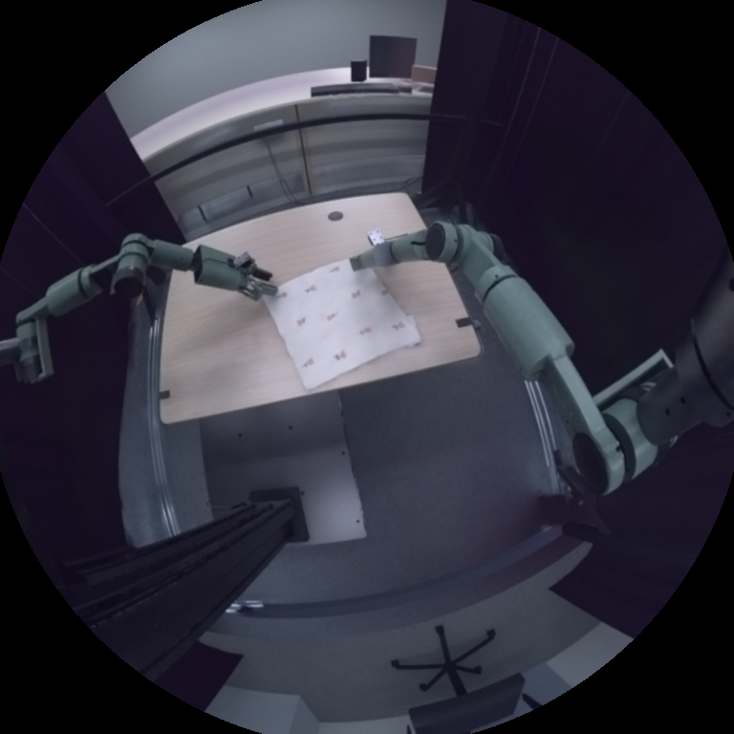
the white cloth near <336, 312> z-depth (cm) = 58.9
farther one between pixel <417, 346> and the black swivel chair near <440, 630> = black swivel chair near <440, 630>
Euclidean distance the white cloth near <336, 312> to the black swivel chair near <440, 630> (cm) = 154.0
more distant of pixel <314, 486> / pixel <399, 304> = pixel <314, 486>
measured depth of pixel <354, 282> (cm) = 61.5
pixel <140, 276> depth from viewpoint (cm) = 28.3
